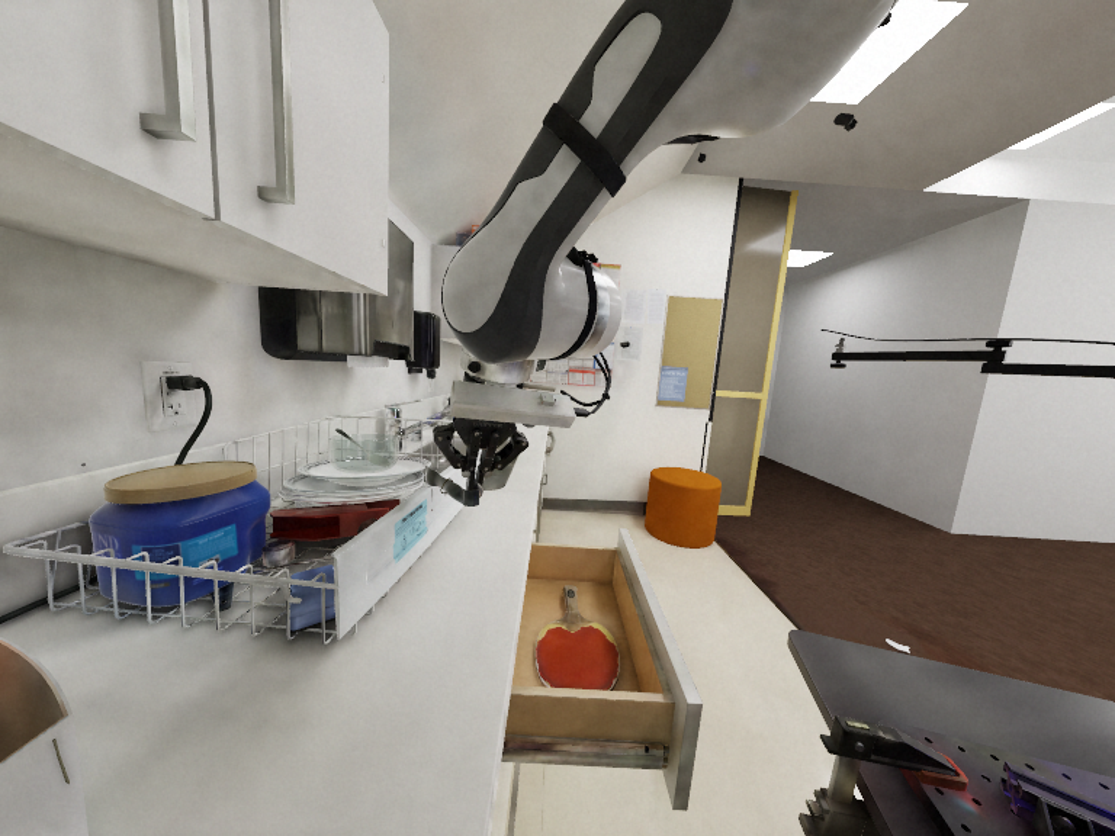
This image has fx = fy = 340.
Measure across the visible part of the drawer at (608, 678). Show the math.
True span ≈ 41.5 cm
Opposite edges: (596, 766), (630, 534)
Apparent span = √((630 − 596)² + (766 − 534)²) = 234 px
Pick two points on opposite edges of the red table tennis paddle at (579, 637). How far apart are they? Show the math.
True span ≈ 14.6 cm
Opposite edges: (537, 637), (614, 637)
Apparent span = 614 − 537 = 77 px
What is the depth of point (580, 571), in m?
0.827
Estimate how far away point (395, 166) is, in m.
1.147
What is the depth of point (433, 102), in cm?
100.0
